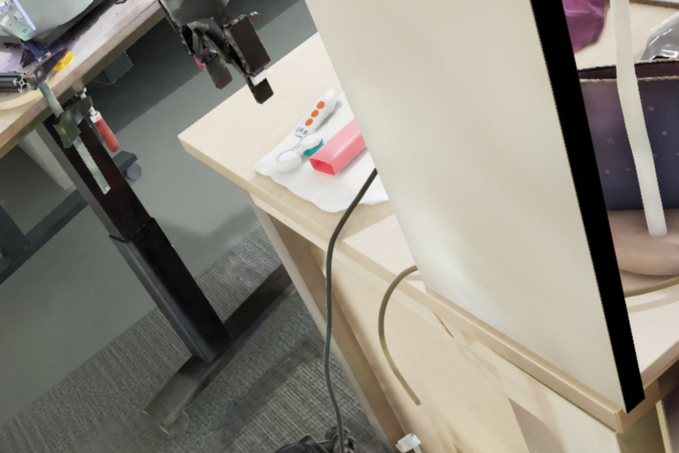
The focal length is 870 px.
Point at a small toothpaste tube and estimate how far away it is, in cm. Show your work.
Pixel: (317, 110)
Edges: (297, 136), (329, 100)
Size in pixels = √((329 - 297)² + (136 - 100)²) = 48 px
Real size ≈ 6.2 cm
Depth = focal length · real size / size in pixels = 870 · 6.2 / 48 = 112.4 cm
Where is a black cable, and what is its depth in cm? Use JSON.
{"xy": [329, 294], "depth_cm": 98.6}
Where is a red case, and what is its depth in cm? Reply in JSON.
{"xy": [344, 153], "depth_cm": 102.5}
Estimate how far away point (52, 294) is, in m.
2.620
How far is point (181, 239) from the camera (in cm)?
252.8
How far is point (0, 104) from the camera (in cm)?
149.9
